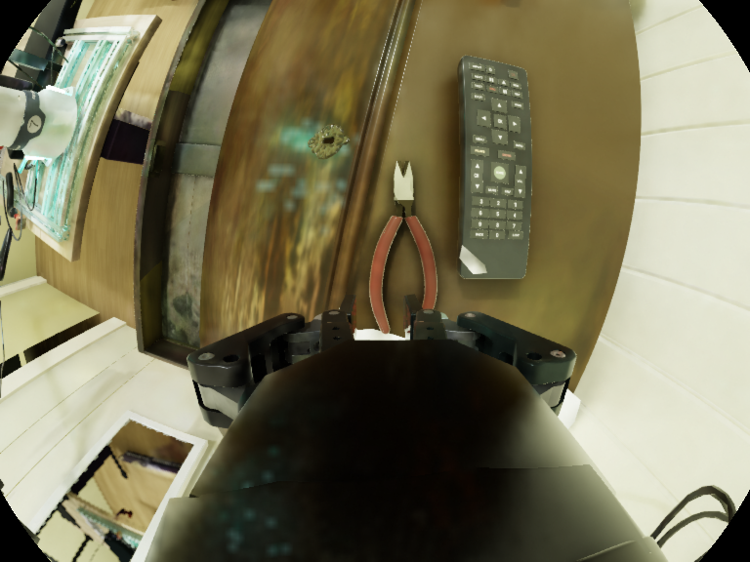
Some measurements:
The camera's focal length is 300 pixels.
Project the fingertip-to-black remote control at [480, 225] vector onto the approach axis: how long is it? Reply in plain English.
Something like 1.9 cm.
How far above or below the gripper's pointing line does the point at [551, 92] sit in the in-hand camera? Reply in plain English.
Roughly 17.8 cm up.
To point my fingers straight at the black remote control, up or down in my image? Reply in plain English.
Up, in its own frame.
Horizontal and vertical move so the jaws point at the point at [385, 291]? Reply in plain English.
You'd go 0.5 cm to the right and 0.0 cm up.
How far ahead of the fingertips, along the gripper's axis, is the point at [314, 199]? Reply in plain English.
It's 7.0 cm.
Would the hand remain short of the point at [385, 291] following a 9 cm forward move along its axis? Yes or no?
No.
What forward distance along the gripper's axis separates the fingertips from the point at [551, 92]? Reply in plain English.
Close to 5.0 cm.
